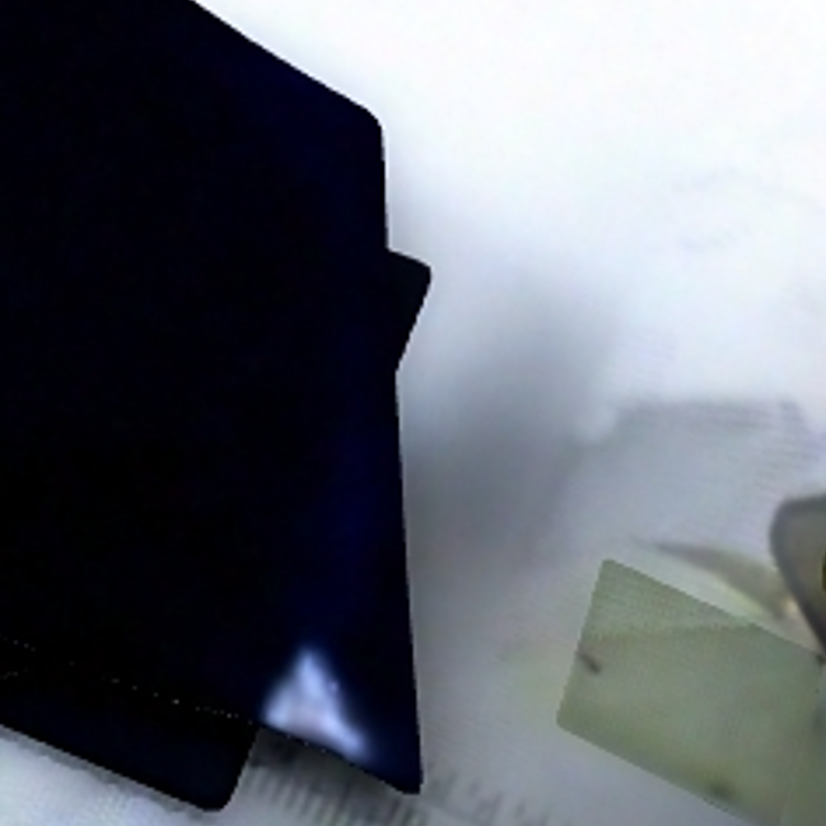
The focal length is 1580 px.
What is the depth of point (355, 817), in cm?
32.2
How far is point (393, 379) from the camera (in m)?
0.35
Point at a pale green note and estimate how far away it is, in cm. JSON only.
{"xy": [705, 736], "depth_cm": 33.3}
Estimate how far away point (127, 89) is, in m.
0.38
